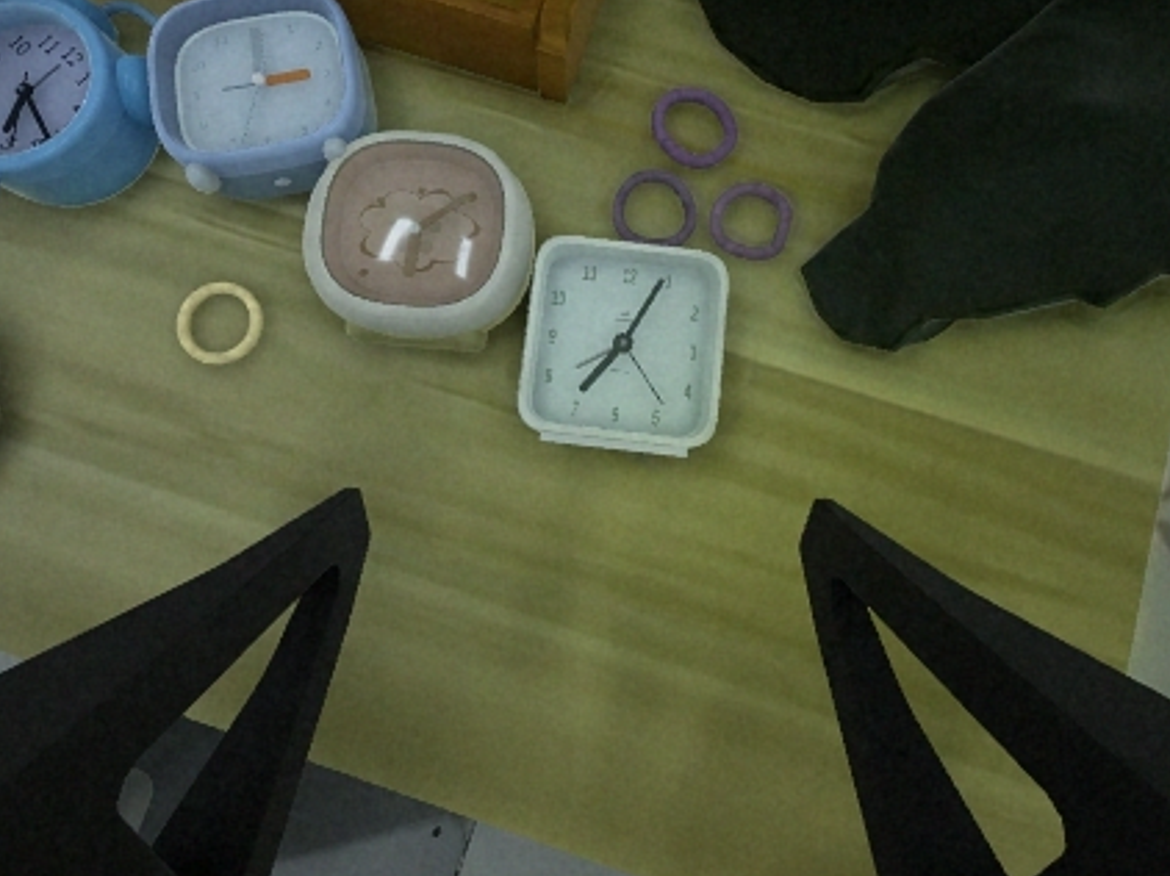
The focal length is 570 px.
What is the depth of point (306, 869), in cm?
51.7
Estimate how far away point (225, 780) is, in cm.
8.7
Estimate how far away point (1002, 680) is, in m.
0.063
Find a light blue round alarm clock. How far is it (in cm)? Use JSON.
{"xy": [31, 54], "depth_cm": 25.3}
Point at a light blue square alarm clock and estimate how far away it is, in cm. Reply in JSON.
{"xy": [273, 45], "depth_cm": 25.9}
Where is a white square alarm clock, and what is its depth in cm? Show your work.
Position in the image: (605, 328)
Opposite edges: (612, 448), (636, 244)
Span in the image = √((636 - 612)² + (448 - 244)²) = 205 px
Actual span ≈ 8.8 cm
Depth = focal length · actual span / span in the image = 570 · 8.8 / 205 = 24.5 cm
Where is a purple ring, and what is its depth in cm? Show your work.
Position in the image: (630, 184)
Opposite edges: (612, 207), (695, 207)
Span in the image = 695 - 612 = 83 px
Actual span ≈ 4.1 cm
Depth = focal length · actual span / span in the image = 570 · 4.1 / 83 = 28.2 cm
